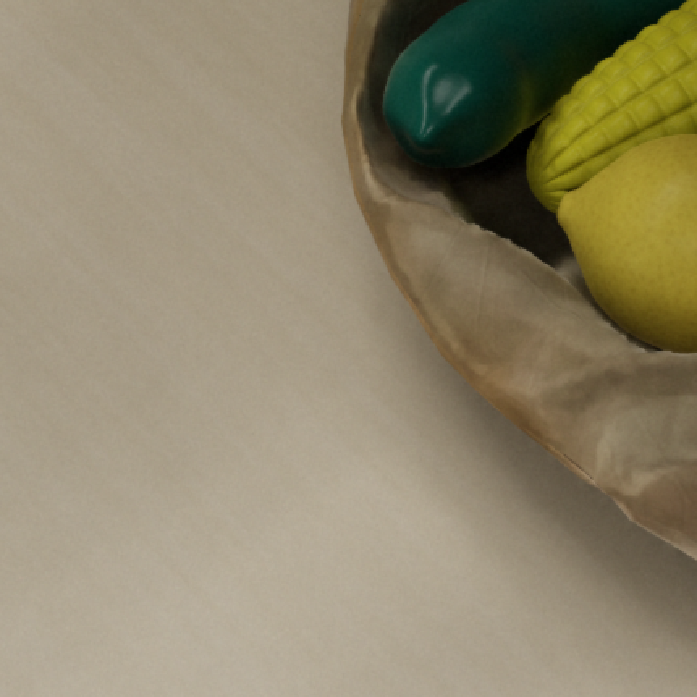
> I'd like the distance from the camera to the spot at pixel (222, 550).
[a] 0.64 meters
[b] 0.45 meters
[b]
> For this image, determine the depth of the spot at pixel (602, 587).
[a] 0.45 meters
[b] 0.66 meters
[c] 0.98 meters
[a]
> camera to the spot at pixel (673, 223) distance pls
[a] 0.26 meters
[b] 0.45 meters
[b]
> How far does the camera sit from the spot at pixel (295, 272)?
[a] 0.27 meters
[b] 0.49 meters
[b]
